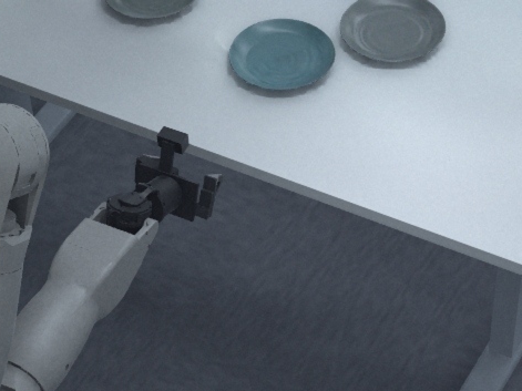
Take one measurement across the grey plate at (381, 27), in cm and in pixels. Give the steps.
Physical size ≈ 18.3 cm
Edges: (340, 31), (445, 31)
Size in pixels = 445 - 340 = 105 px
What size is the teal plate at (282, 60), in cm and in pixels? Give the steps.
Physical size ≈ 18.4 cm
Edges: (229, 54), (335, 54)
Size in pixels = 335 - 229 = 106 px
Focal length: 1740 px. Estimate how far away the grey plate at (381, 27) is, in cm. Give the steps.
Depth = focal length · physical size / size in pixels = 1740 · 18.3 / 105 = 303.3 cm
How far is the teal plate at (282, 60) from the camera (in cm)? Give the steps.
Depth = focal length · physical size / size in pixels = 1740 · 18.4 / 106 = 302.0 cm
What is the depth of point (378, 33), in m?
3.07
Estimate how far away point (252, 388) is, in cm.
352.6
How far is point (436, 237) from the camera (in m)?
2.76
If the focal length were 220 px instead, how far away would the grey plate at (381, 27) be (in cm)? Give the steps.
Depth = focal length · physical size / size in pixels = 220 · 18.3 / 105 = 38.3 cm
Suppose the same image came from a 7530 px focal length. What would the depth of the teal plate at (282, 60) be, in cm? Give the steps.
Depth = focal length · physical size / size in pixels = 7530 · 18.4 / 106 = 1307.1 cm
